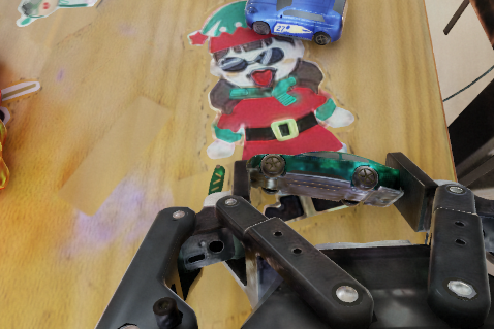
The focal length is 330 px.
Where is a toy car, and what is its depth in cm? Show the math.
Location: (307, 177)
Endpoints: (246, 164), (403, 188)
Size in the image = √((403 - 246)² + (188 - 164)²) = 159 px
Physical size ≈ 6.9 cm
Depth = focal length × physical size / size in the image = 330 × 6.9 / 159 = 14.3 cm
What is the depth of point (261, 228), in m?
0.098
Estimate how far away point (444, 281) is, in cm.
7.7
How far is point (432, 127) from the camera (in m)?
0.197
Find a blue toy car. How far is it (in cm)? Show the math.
Location: (301, 14)
Endpoints: (245, 2), (344, 19)
Size in the image = √((344 - 245)² + (19 - 2)²) = 100 px
Physical size ≈ 6.7 cm
Depth = focal length × physical size / size in the image = 330 × 6.7 / 100 = 22.1 cm
